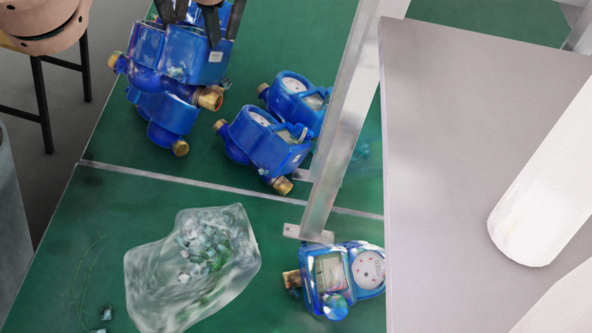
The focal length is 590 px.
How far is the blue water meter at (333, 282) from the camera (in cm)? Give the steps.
Real span ≈ 12.2 cm
Edges: (333, 243), (334, 320)
Span in the image = √((334 - 333)² + (320 - 243)²) = 77 px
Depth = focal length × real span / span in the image = 590 × 12.2 / 77 = 93.5 cm
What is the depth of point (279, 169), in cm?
107.5
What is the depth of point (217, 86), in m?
1.275
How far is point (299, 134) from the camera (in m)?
1.120
